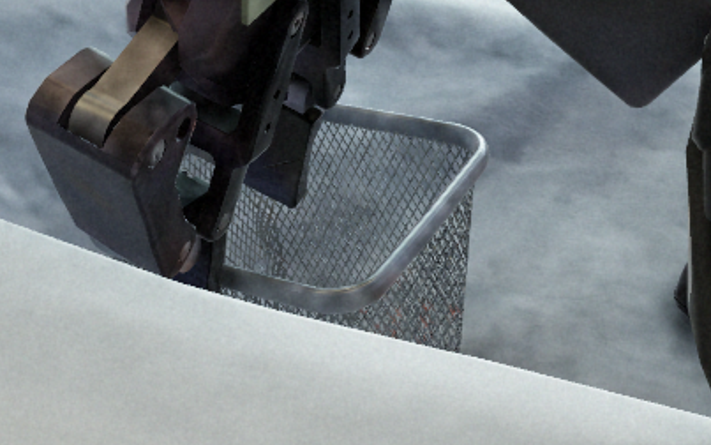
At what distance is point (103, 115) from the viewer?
0.239 meters

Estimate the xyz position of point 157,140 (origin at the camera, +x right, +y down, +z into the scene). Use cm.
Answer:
(-3.9, -1.6, 23.9)

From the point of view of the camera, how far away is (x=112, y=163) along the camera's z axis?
0.237 m

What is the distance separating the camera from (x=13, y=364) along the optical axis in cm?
15.1

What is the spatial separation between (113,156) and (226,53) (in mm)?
37

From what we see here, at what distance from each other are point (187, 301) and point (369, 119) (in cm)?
21.1

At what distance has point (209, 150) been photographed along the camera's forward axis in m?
0.286

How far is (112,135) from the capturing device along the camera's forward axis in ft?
0.778

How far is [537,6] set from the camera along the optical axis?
0.590 ft

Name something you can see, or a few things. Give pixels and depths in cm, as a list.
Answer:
- grey mesh cup (477, 163): 37.4 cm

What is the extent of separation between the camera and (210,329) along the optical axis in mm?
182

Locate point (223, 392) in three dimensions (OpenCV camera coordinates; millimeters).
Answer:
(-17, 21, 153)

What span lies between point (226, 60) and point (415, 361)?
0.098 metres

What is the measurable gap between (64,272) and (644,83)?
9.5 cm

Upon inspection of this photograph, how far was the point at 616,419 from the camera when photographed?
17.3cm

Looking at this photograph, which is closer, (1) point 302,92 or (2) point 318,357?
(2) point 318,357
